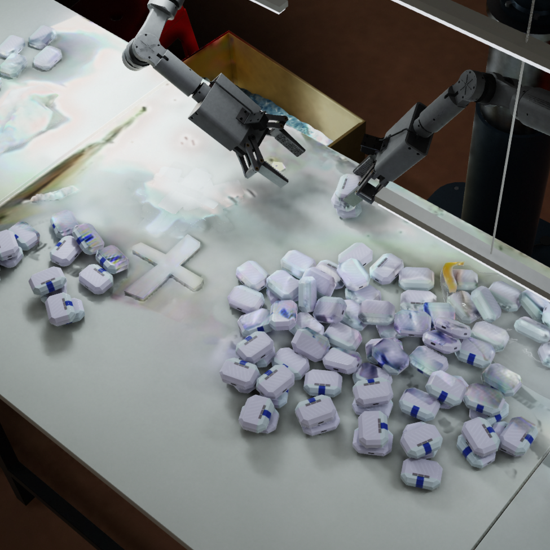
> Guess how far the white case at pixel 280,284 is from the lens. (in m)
1.80
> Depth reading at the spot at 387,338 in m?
1.76
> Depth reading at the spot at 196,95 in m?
1.86
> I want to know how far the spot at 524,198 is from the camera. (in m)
2.07
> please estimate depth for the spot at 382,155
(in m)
1.78
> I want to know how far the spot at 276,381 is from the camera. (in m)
1.69
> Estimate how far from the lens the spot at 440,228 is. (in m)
1.24
